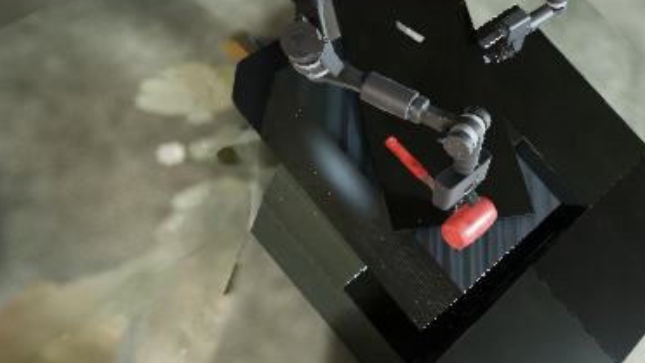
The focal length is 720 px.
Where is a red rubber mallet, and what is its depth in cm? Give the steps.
Pixel: (456, 237)
Opposite edges: (446, 242), (488, 200)
Span in the image = sqrt((488 - 446)^2 + (242 - 200)^2) = 59 px
True span: about 13.3 cm
Depth = focal length * true span / span in the image = 720 * 13.3 / 59 = 162.3 cm
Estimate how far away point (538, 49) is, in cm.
249.5
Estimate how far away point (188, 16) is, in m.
2.813
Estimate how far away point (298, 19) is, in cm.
136.8
